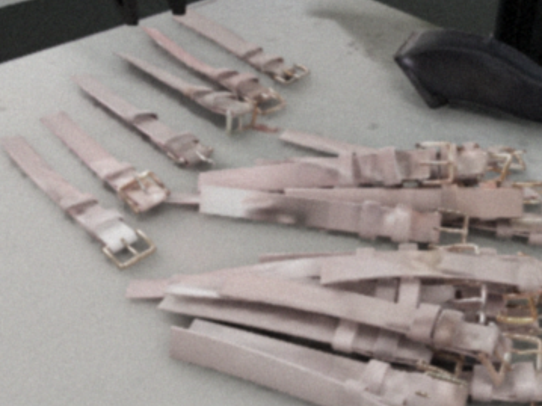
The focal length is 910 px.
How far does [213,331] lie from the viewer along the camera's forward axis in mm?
481

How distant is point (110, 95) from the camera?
70.8 centimetres

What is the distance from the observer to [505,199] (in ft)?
1.805

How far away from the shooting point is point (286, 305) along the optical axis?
0.473 meters

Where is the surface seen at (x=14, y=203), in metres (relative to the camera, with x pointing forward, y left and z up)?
(0.603, 0.162, -0.001)

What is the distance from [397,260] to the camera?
1.563 feet

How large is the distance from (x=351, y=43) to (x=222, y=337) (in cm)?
40.5

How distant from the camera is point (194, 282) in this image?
50.4 centimetres

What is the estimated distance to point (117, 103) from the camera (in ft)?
2.287

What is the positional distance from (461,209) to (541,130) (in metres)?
0.164

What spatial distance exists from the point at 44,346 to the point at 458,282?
22.0cm

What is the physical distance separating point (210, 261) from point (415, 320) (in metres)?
0.150

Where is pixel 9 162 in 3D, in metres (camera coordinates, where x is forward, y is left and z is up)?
(0.644, 0.175, 0.026)

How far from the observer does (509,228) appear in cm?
55.7

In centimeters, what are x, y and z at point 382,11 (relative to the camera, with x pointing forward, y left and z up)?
(87.0, -10.6, 18.1)

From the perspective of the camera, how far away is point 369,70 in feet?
2.512
